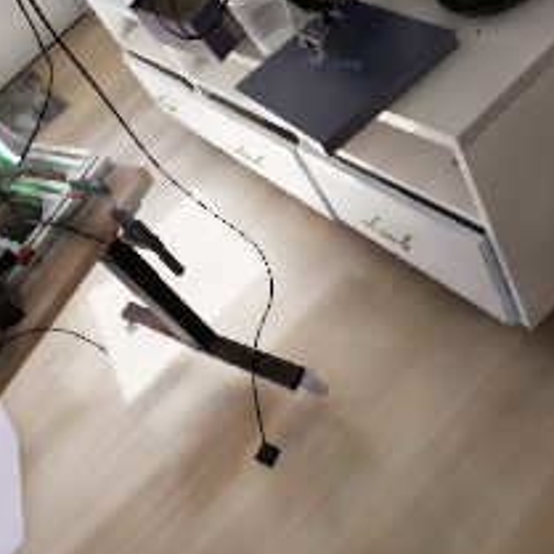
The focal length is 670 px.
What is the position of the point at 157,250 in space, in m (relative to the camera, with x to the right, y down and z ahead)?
(-0.187, -0.043, 1.020)

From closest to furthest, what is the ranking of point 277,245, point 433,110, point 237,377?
point 433,110, point 237,377, point 277,245

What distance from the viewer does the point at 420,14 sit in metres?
1.16

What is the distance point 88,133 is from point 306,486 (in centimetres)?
198.2

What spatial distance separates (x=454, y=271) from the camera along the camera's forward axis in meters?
1.31

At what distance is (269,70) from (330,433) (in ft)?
2.54

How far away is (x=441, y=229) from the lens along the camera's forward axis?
3.917ft

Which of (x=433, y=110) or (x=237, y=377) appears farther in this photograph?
(x=237, y=377)

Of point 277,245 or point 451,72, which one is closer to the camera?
point 451,72

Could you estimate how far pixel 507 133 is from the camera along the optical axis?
100.4 cm

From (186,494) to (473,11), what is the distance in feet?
3.80

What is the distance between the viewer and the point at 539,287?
1.25 metres

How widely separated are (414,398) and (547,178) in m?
0.55

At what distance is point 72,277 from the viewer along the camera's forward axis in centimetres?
100.0

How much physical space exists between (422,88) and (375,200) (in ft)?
1.12

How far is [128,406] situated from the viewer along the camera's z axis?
179.0cm

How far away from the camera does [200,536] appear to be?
1.47 m

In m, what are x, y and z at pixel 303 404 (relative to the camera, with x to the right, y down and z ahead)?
(0.054, 0.286, 1.550)

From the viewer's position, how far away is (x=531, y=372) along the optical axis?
1.36 meters

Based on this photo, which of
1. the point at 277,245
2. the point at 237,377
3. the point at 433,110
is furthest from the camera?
the point at 277,245

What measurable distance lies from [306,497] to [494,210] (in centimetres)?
71.3

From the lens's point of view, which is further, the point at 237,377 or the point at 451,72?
the point at 237,377

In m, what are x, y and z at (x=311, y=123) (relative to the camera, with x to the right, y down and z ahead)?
(0.052, -0.248, 1.066)
